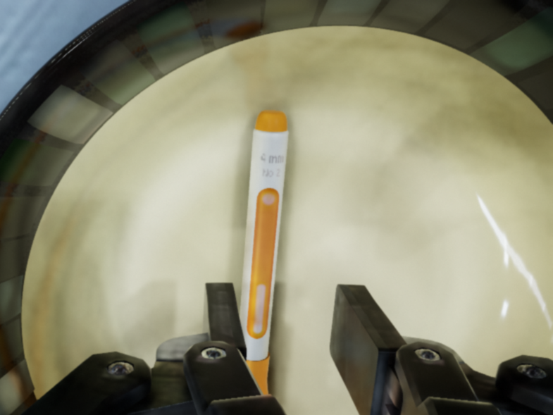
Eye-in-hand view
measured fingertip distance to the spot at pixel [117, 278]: 0.054 m
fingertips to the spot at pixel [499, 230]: 0.077 m
